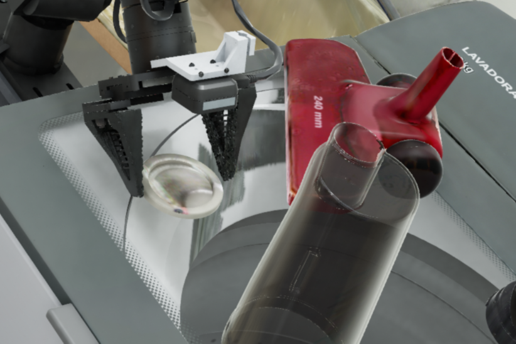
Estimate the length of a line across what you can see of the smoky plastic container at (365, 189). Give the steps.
Actual size ~ 8.3 cm
Edges: (278, 227), (385, 282)
Size in pixels = sqrt((385 - 278)**2 + (282 - 227)**2) = 120 px
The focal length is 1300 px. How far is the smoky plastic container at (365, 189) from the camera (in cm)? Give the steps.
Depth = focal length * actual size / size in pixels = 1300 * 8.3 / 120 = 89.9 cm
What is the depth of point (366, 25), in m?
1.72
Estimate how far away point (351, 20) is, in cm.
173.7
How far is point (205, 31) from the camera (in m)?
1.91
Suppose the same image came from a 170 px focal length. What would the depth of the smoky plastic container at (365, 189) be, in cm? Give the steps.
Depth = focal length * actual size / size in pixels = 170 * 8.3 / 120 = 11.8 cm
